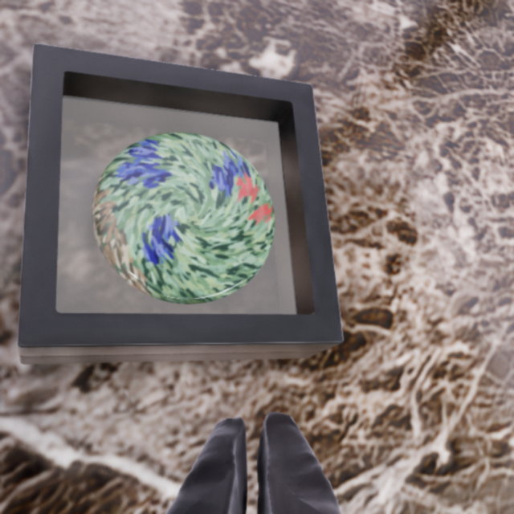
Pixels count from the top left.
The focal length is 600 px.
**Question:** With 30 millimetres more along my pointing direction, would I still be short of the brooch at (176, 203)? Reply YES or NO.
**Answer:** YES

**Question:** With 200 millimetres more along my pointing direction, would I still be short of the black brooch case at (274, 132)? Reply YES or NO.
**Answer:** NO

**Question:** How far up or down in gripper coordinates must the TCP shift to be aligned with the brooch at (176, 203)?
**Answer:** 14 millimetres up

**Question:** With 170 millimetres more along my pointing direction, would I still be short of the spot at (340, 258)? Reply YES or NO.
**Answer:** NO

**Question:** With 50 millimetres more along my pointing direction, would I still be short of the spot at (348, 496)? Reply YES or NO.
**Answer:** NO

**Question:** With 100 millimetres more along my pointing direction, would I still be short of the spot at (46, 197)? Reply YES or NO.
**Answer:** NO

